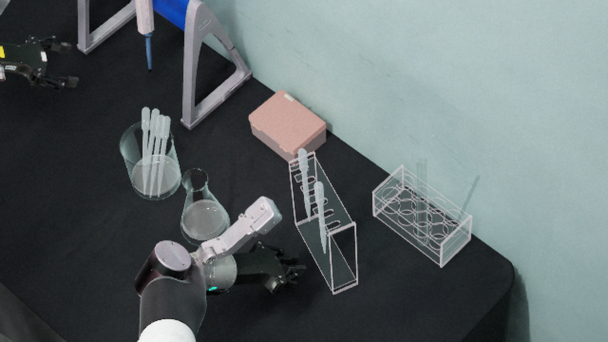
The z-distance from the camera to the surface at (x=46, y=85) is 211 cm.
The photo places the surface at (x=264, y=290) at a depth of 215 cm.
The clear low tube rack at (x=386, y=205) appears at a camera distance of 222 cm.
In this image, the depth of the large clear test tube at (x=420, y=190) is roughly 208 cm.
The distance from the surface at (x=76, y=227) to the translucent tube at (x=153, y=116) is 24 cm.
